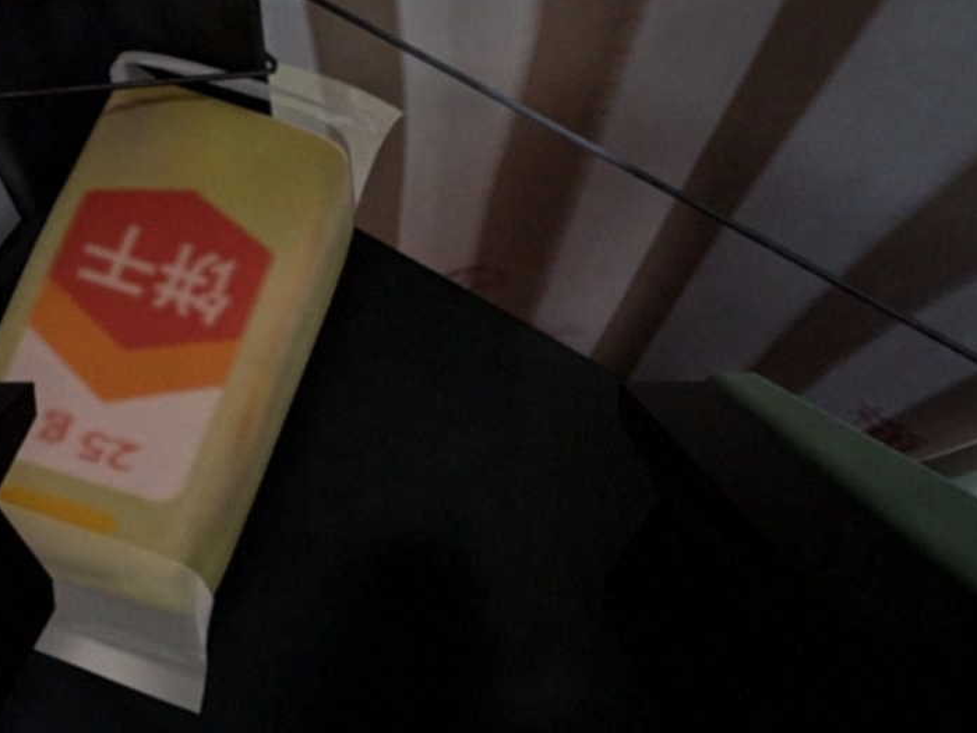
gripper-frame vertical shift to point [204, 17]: up 4cm
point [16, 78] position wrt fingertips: left 4cm / up 4cm / forward 7cm
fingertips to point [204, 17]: 8cm
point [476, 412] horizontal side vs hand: right
